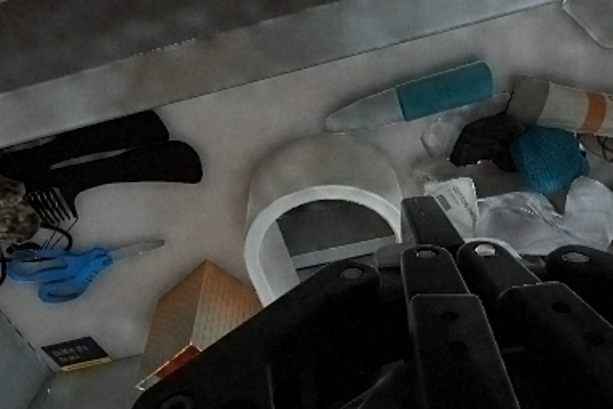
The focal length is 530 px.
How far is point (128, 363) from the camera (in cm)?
52.0
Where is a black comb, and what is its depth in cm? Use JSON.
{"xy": [190, 171], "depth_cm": 40.6}
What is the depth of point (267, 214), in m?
0.352
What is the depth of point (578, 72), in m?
0.379
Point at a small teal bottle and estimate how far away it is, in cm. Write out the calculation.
Position in the image: (411, 99)
Opposite edges: (325, 125), (493, 77)
Size in the image = √((493 − 325)² + (125 − 77)²) = 175 px
True size ≈ 11.6 cm
Depth = focal length × true size ÷ size in the image = 530 × 11.6 ÷ 175 = 35.1 cm
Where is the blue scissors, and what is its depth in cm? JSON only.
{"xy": [77, 264], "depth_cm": 44.9}
